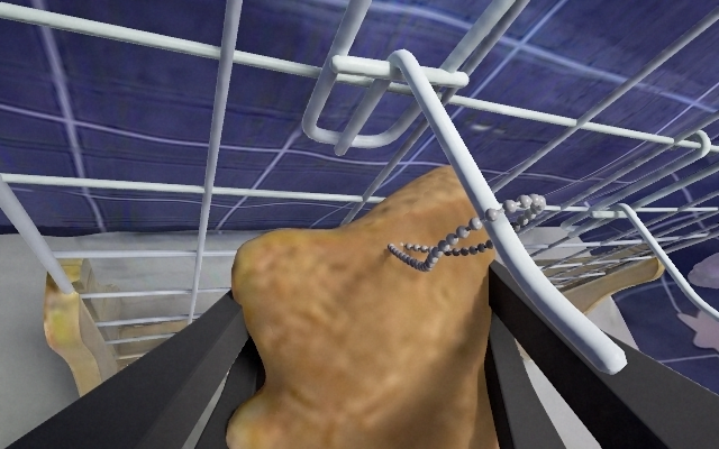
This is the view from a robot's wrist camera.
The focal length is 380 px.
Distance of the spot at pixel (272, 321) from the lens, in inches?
From the lens, the spot at pixel (272, 321) is about 3.2 inches away.
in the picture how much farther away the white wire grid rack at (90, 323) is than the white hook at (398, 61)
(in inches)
The additional distance from the camera to the white wire grid rack at (90, 323), beyond the white hook at (398, 61), is 4.4 inches.
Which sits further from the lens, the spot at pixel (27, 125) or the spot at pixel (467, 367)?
Comparing how far the spot at pixel (467, 367) and the spot at pixel (27, 125) are from the camera, the farther is the spot at pixel (27, 125).
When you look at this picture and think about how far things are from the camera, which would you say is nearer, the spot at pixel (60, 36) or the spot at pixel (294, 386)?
Out of the spot at pixel (60, 36) and the spot at pixel (294, 386), closest to the camera is the spot at pixel (294, 386).
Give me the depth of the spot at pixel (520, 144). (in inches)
The spot at pixel (520, 144) is at a depth of 11.6 inches.
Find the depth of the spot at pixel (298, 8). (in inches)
From where the picture was taken, the spot at pixel (298, 8) is about 5.5 inches away.
